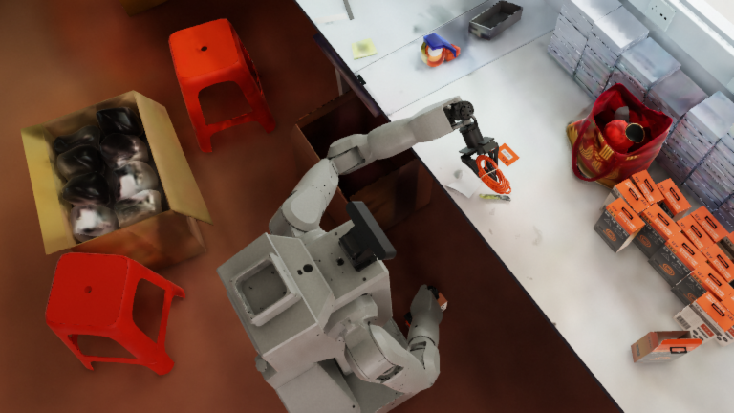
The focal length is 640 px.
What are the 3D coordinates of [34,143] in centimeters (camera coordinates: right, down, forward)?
(-138.6, -26.1, 267.8)

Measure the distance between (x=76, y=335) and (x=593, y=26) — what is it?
2281 millimetres

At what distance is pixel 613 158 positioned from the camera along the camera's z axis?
1.934 metres

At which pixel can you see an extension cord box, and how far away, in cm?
(682, 262), 181.6 cm

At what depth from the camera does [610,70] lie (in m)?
2.063

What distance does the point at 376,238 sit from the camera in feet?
5.103

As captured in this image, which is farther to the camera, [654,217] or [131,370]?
[131,370]

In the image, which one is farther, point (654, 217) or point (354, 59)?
point (354, 59)

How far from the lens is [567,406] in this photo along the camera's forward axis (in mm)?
2523

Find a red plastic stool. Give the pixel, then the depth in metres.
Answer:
(186, 52), 2.795 metres

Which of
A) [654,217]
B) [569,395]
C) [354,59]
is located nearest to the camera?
[654,217]

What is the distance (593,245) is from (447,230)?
0.927m

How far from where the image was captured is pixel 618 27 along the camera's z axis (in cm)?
199.8

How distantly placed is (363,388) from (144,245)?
1074 mm

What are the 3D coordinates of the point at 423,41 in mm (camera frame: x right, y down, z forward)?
(207, -599, 2331)

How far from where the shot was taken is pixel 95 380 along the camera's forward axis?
2.679 m

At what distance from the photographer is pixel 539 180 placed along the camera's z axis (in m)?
2.117

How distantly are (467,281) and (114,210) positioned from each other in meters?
1.517

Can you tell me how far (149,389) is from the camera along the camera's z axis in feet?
8.694
